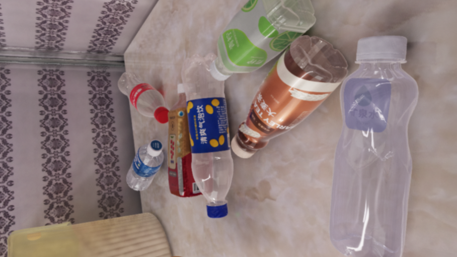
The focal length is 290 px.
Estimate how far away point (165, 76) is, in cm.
63.6
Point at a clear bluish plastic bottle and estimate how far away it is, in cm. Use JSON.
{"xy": [363, 194], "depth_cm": 21.6}
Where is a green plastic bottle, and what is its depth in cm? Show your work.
Location: (244, 33)
Edge pixels: (241, 8), (280, 52)
Size in the image = √((280 - 241)² + (52 - 8)²) = 59 px
True size ≈ 6.7 cm
Distance = focal length · true size / size in the image = 290 · 6.7 / 59 = 32.9 cm
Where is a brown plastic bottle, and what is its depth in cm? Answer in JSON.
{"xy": [285, 87], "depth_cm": 26.5}
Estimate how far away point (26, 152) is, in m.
0.762
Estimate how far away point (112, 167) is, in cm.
86.0
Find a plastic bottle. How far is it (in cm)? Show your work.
Location: (208, 122)
Edge pixels: (200, 54), (217, 209)
Size in the image = √((217 - 200)² + (209 - 54)²) = 156 px
True size ≈ 22.2 cm
Distance = focal length · true size / size in the image = 290 · 22.2 / 156 = 41.3 cm
